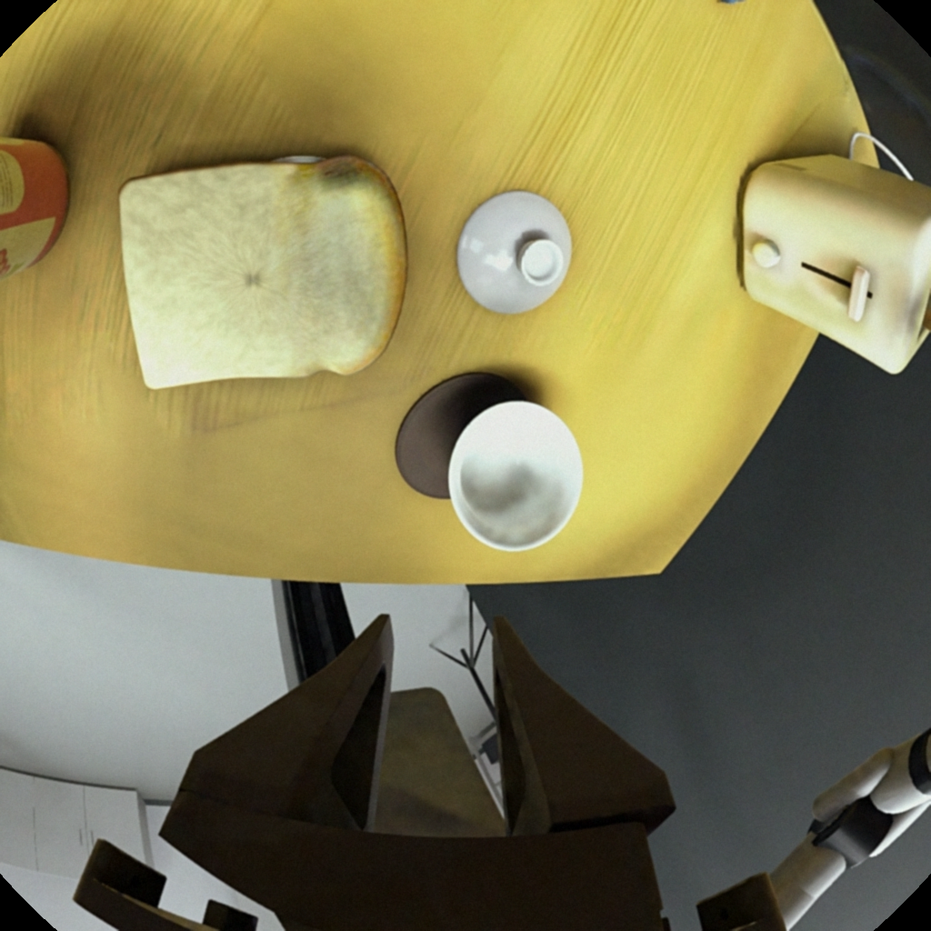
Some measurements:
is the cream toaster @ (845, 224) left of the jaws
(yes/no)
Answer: No
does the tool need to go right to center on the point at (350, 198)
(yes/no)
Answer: No
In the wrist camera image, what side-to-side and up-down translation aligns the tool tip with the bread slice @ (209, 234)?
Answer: 9.3 cm to the left / 12.6 cm up
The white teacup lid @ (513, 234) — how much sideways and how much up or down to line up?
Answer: 3.2 cm to the right / 12.5 cm up
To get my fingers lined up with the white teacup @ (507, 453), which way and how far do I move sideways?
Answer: 3.6 cm to the right
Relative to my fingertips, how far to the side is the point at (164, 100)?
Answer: 12.6 cm to the left
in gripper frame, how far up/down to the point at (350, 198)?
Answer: 13.5 cm up
